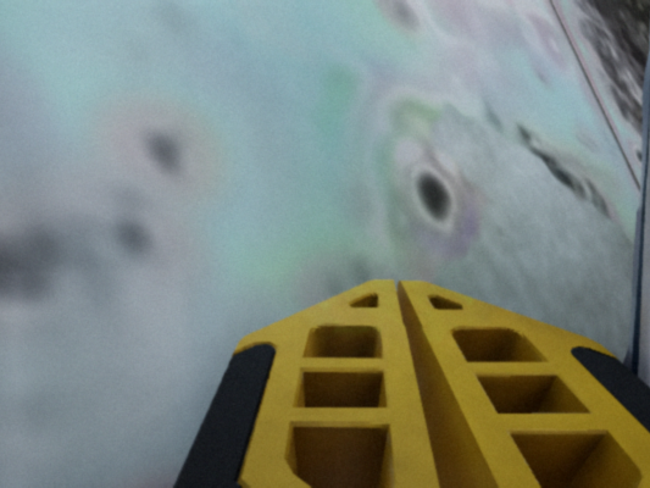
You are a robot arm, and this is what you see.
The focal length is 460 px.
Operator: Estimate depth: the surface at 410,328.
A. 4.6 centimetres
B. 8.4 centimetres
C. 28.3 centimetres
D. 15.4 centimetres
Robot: B
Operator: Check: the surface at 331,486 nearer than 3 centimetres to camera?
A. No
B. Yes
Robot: A
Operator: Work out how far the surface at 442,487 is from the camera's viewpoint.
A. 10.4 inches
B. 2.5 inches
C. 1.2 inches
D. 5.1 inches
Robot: B
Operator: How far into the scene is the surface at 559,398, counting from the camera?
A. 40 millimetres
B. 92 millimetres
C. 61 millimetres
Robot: C
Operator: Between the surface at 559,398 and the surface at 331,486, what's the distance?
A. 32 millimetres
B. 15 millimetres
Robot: A
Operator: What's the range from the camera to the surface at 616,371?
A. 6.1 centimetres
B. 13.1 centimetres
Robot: A
